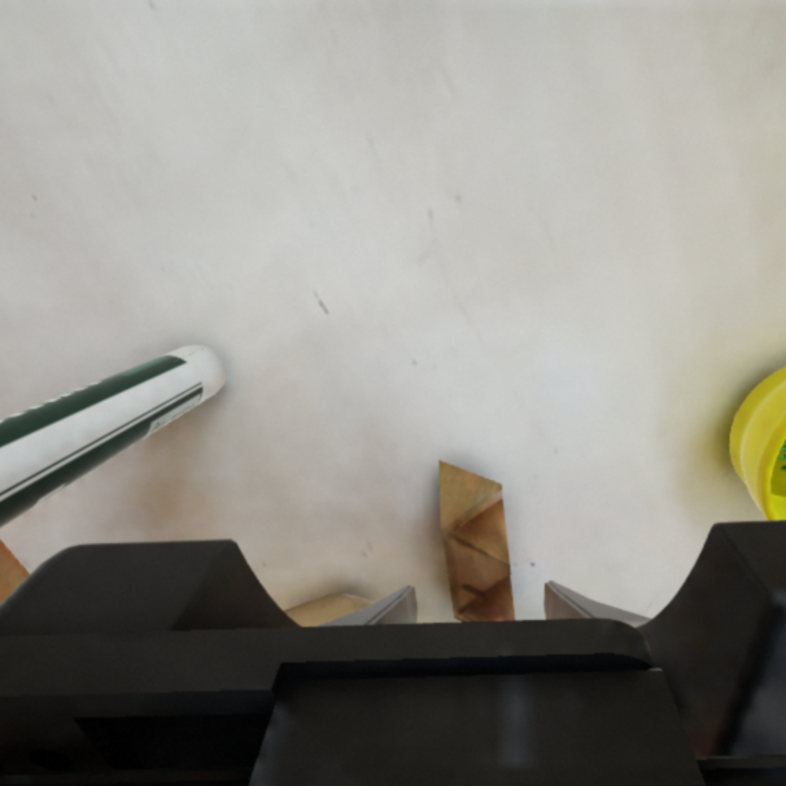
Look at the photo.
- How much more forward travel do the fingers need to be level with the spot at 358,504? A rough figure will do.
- It's 0.03 meters.
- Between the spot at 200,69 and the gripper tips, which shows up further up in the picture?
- In the picture, the spot at 200,69 appears further up.
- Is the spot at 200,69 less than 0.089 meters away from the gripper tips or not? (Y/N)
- N.
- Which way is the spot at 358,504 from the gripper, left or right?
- Left, no doubt.
